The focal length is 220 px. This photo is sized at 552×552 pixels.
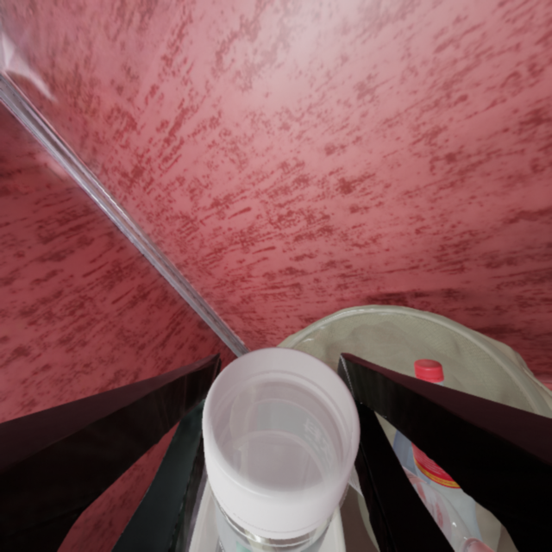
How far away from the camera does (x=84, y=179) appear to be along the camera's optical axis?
52.9 centimetres

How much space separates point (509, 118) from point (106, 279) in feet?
2.452

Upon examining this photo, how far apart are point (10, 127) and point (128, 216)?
0.863 feet

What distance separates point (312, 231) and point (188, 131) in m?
0.255

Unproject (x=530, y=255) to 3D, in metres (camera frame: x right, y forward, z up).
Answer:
(0.310, 0.271, 0.025)

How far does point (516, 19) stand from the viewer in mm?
175

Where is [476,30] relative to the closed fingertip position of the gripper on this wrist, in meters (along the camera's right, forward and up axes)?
(0.166, 0.106, 0.239)

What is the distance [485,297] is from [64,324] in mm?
788

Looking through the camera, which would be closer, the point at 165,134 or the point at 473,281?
the point at 473,281

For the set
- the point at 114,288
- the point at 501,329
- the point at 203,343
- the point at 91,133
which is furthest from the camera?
the point at 203,343

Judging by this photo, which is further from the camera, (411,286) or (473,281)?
(411,286)

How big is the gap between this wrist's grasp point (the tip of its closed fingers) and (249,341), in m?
0.741

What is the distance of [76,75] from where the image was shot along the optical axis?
1.241 feet

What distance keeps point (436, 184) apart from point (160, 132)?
1.394 feet

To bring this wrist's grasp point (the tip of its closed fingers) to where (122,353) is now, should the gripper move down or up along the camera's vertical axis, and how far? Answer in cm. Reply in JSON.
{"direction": "down", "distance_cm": 15.8}

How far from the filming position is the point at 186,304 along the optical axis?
2.318 ft

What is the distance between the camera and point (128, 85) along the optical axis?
349 mm

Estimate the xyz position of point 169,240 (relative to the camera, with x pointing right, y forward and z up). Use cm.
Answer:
(-28.1, 58.7, 9.4)

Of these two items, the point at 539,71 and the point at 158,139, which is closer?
the point at 539,71

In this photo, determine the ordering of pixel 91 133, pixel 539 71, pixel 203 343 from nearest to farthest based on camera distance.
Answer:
pixel 539 71 → pixel 91 133 → pixel 203 343

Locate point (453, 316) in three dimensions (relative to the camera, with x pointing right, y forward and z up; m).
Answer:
(0.295, 0.371, -0.068)

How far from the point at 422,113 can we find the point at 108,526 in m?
0.917

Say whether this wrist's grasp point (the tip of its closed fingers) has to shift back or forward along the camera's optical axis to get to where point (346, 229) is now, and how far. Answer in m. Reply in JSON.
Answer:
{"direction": "forward", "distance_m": 0.269}

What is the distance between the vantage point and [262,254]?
0.466 m

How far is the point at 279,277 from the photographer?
1.603ft

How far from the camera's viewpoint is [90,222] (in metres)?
0.551

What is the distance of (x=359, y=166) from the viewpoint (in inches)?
11.22
